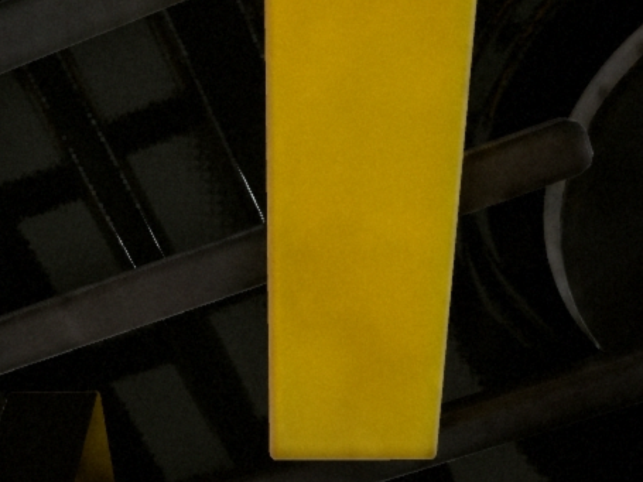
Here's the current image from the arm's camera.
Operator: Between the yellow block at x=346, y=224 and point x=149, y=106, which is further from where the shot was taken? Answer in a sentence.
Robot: Point x=149, y=106, it's more distant.
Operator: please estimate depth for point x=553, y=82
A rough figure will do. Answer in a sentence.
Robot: It's 9 inches away.
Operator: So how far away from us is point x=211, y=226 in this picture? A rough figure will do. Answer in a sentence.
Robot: It's roughly 9 inches from the lens.
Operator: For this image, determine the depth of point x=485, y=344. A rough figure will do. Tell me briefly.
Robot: Somewhere near 11 inches.
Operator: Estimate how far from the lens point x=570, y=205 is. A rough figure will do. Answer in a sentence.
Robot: It's about 9 inches away.
